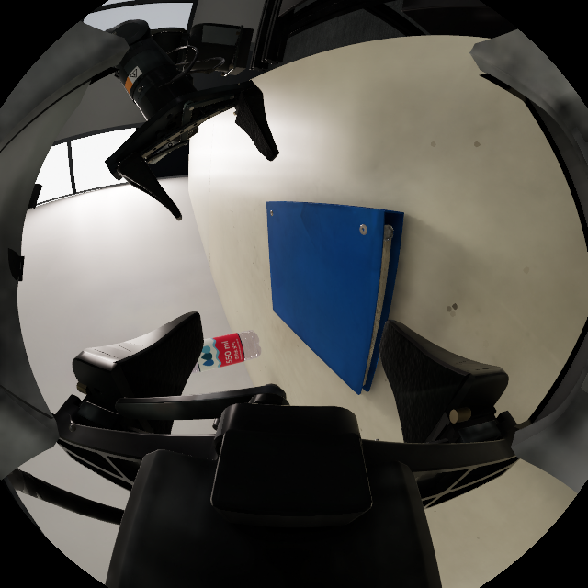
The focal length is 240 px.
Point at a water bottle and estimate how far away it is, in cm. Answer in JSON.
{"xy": [231, 350], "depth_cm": 44.3}
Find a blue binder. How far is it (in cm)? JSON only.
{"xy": [313, 293], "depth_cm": 22.6}
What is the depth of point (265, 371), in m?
0.489
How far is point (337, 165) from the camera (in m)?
0.185
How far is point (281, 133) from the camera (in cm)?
25.8
